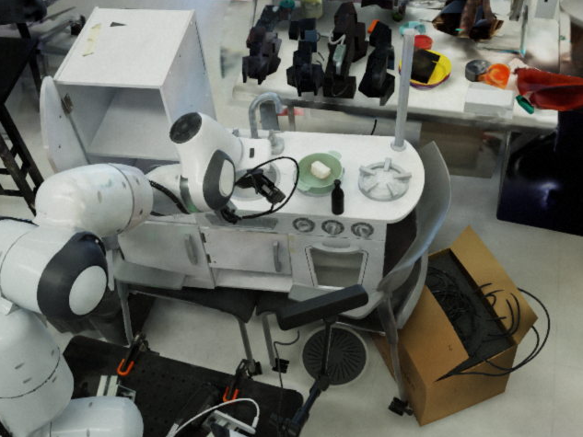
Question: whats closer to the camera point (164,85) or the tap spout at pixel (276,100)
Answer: Point (164,85)

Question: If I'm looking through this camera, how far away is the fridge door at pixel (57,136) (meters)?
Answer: About 1.38 m

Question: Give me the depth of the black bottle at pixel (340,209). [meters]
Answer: About 1.63 m

